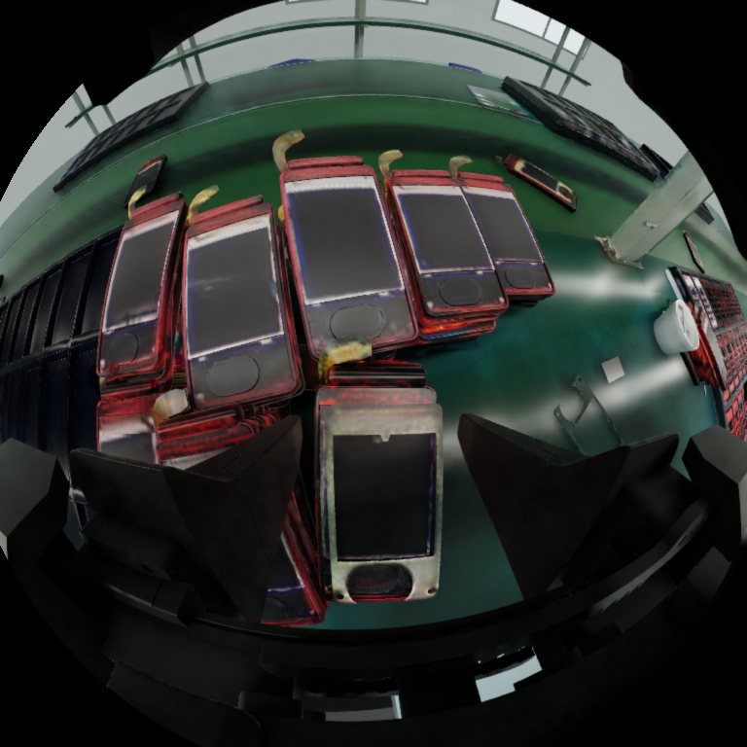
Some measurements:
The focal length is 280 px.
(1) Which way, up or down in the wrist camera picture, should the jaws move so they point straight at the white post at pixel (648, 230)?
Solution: Up, in the camera frame.
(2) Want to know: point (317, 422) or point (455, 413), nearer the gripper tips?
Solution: That would be point (317, 422).
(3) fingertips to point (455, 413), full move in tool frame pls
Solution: Go 0.058 m to the right, 0.031 m down and 0.070 m forward.
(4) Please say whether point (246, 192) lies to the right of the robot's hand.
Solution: No.
